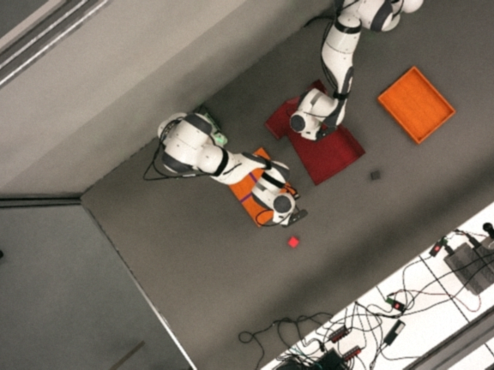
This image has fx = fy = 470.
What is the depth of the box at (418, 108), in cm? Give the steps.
True span: about 29.0 cm
Endpoints: (395, 82), (436, 128)
Span in the image = sqrt((436 - 395)^2 + (128 - 82)^2) = 62 px
Distance from the camera = focal length * true span / span in the image = 470 * 29.0 / 62 = 219.8 cm
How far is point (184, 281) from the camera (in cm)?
230.6
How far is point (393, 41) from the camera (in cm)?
225.3
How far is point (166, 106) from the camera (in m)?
2.092
